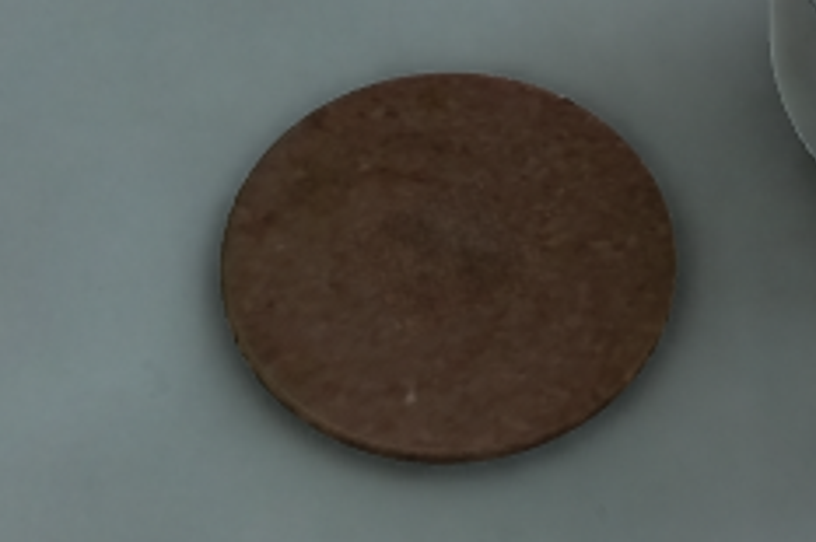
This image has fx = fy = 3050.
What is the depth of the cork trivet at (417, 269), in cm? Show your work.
Physical size ~ 18.2 cm
Endpoints: (221, 269), (675, 269)
Apparent size = 675 - 221 = 454 px
Distance from the camera = focal length * physical size / apparent size = 3050 * 18.2 / 454 = 122.3 cm
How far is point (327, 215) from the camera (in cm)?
125.0
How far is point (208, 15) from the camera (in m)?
1.312
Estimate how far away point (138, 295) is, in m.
1.253
